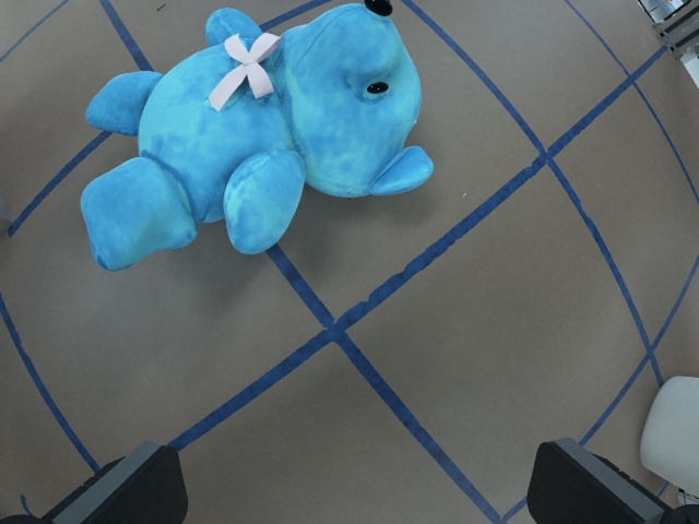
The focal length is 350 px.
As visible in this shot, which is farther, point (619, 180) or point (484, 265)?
point (619, 180)

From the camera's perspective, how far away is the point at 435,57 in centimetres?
26.6

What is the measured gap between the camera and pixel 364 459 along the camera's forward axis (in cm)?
23.2

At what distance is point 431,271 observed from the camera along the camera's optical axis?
249 millimetres

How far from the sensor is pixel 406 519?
231 millimetres

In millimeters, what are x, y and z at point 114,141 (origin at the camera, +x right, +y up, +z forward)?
(-194, 99, 229)

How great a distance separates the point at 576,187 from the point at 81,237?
1.418 ft

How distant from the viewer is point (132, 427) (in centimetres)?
21.4

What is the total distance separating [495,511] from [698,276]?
0.39m

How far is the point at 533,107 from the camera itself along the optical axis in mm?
274

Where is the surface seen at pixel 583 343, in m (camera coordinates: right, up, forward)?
(0.213, -0.074, 0.261)

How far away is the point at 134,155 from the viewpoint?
9.09 inches

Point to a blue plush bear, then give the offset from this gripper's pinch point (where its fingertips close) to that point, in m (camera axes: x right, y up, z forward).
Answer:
(305, 111), offset (-0.024, 0.127, 0.089)

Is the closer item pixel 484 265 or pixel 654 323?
pixel 484 265

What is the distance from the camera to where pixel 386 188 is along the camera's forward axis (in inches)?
7.59

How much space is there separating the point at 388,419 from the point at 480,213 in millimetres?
172

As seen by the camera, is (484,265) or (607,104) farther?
(607,104)

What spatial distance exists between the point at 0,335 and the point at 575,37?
2.268 feet
